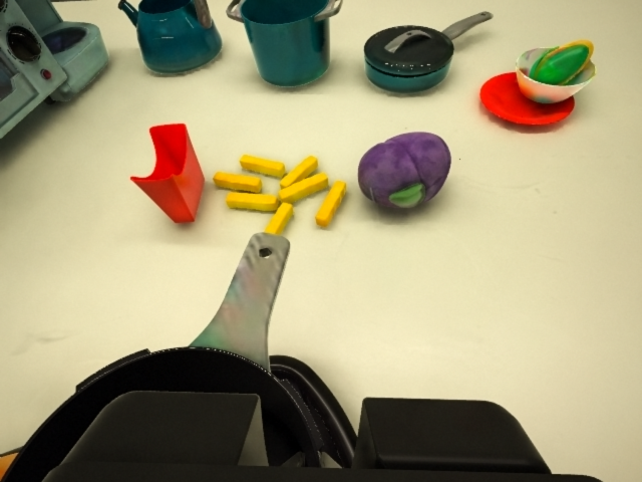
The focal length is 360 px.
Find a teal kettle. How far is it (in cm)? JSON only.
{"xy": [182, 43], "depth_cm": 50.1}
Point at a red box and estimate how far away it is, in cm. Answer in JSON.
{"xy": [182, 165], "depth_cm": 37.5}
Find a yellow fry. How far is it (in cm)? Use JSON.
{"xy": [299, 187], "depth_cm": 35.5}
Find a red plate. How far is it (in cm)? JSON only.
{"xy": [520, 106], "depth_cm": 40.8}
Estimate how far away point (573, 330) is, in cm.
26.2
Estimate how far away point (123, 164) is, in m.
0.421
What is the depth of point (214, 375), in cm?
17.5
